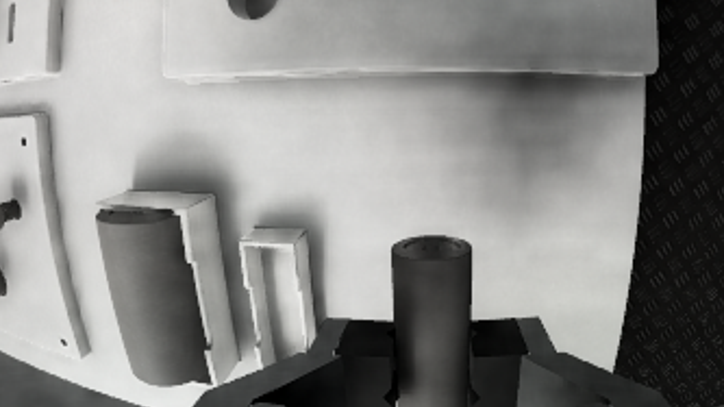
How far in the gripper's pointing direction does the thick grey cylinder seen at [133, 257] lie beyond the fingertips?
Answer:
Close to 1.7 centimeters.
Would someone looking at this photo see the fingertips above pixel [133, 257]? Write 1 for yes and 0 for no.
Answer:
0.
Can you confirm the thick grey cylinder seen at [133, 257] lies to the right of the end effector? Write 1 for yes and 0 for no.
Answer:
0
